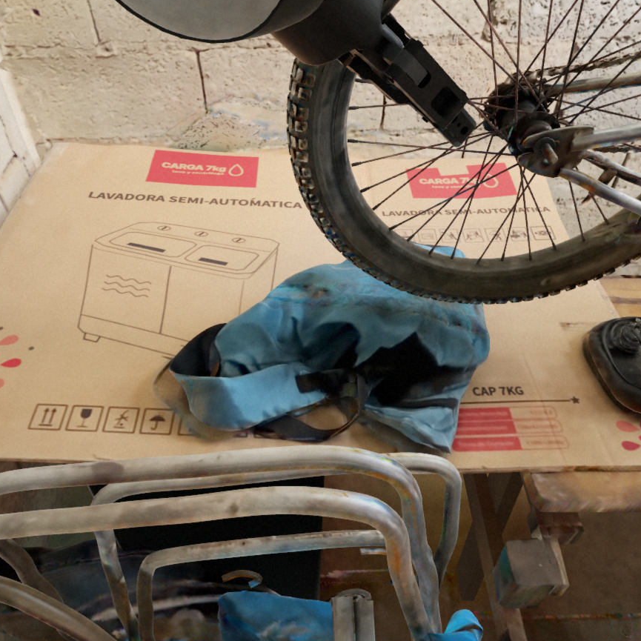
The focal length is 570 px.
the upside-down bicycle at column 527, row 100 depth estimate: 622mm.
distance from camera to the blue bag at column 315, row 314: 863mm.
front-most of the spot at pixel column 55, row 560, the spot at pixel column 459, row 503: The spot at pixel column 459, row 503.
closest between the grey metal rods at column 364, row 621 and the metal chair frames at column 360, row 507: The metal chair frames.
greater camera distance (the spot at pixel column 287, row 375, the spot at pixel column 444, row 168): The spot at pixel column 444, row 168.
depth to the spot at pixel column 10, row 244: 1067mm.
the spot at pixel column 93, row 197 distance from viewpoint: 1187mm.
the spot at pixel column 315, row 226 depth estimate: 1171mm.
